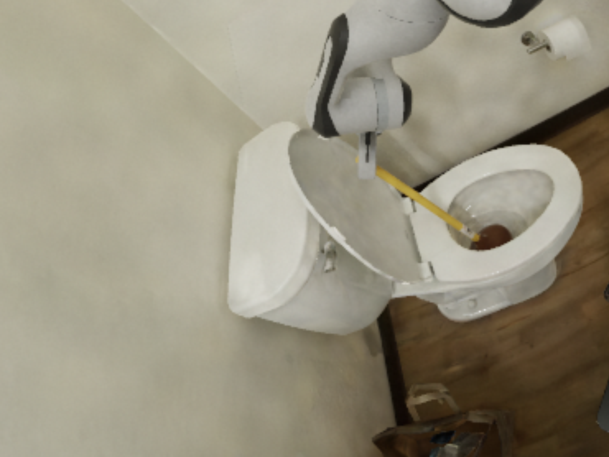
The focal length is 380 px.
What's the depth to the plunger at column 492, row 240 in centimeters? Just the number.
96.1
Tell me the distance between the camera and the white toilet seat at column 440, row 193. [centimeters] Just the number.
98.2
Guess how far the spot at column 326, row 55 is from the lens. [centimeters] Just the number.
47.8
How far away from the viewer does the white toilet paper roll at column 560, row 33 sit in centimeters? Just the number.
82.3
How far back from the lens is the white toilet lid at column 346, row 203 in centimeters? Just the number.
78.7
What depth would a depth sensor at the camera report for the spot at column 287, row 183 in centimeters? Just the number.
77.0
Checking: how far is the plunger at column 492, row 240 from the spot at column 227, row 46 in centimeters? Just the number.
91.6
